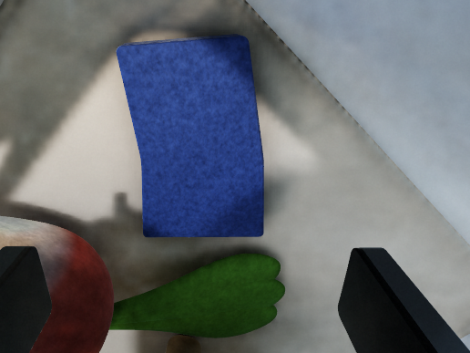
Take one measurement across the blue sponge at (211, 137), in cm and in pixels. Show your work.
True size ≈ 5.3 cm
Opposite edges: (138, 146), (260, 131)
Apparent size = sqrt((260 - 138)^2 + (146 - 131)^2) = 123 px
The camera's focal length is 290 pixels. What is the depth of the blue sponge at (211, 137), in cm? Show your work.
Depth = focal length * true size / apparent size = 290 * 5.3 / 123 = 12.5 cm
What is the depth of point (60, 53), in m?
0.12
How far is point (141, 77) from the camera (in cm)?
11.2
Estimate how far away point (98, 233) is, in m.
0.16
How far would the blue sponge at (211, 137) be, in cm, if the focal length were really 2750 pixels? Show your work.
Depth = focal length * true size / apparent size = 2750 * 5.3 / 123 = 118.5 cm
